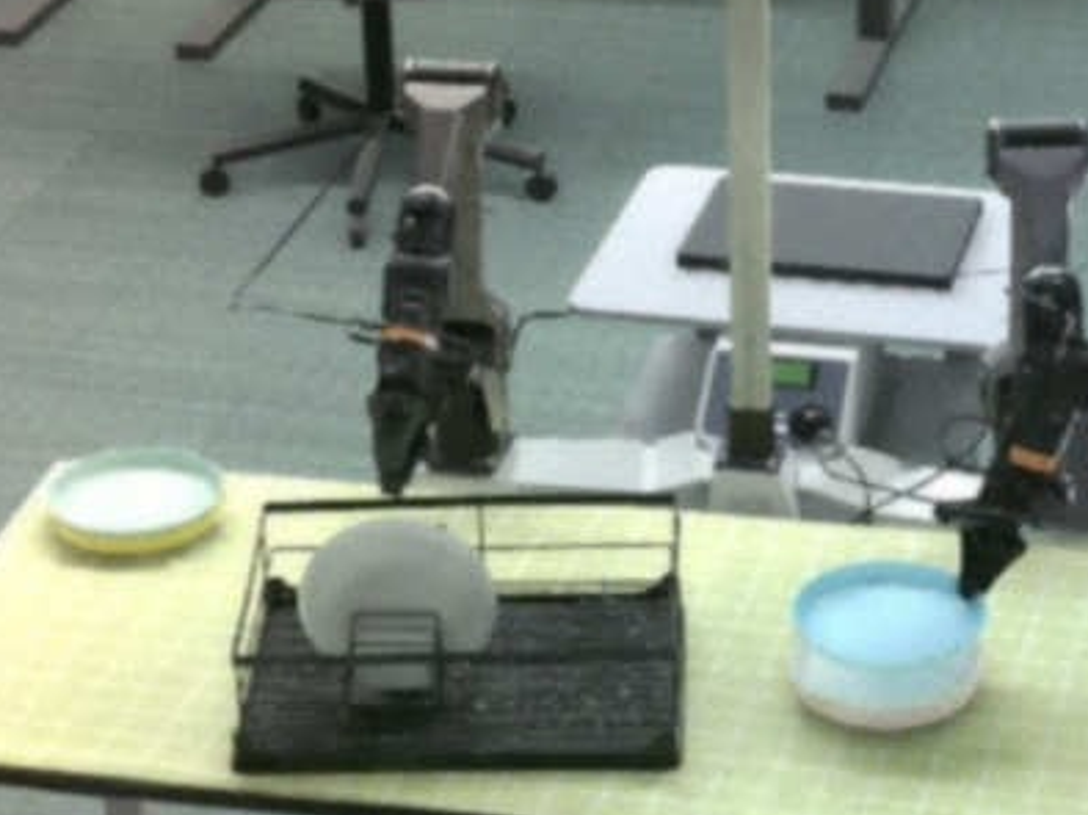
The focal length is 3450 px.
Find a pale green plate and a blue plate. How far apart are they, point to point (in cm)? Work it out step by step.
Pale green plate: at (95, 504), depth ≈ 356.1 cm
Blue plate: at (909, 595), depth ≈ 328.5 cm
Offset across the image ≈ 83.3 cm
Depth offset = 356.1 - 328.5 = 27.6 cm
Total distance = sqrt(offset across the image^2 + depth offset^2) = sqrt(83.3^2 + 27.6^2) = 87.8 cm
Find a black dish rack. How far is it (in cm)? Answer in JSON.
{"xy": [647, 653], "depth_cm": 307.8}
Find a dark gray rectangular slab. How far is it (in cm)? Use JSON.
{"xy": [827, 227], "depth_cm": 399.0}
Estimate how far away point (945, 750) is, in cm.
316.4
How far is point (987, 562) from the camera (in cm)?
322.9
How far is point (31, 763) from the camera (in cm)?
315.6
